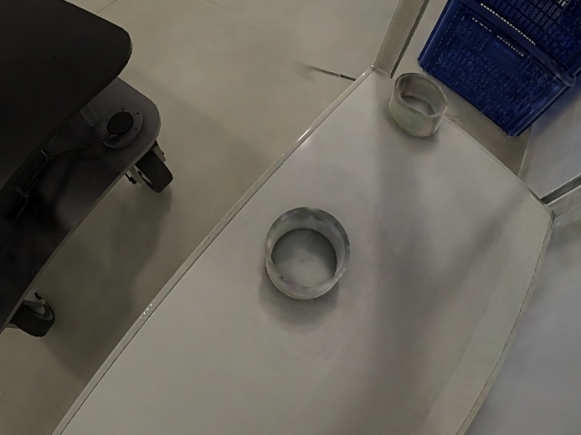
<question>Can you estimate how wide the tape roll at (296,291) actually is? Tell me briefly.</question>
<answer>I'd say 90mm.</answer>
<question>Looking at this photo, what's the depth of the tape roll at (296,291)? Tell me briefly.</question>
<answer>306mm from the camera.</answer>
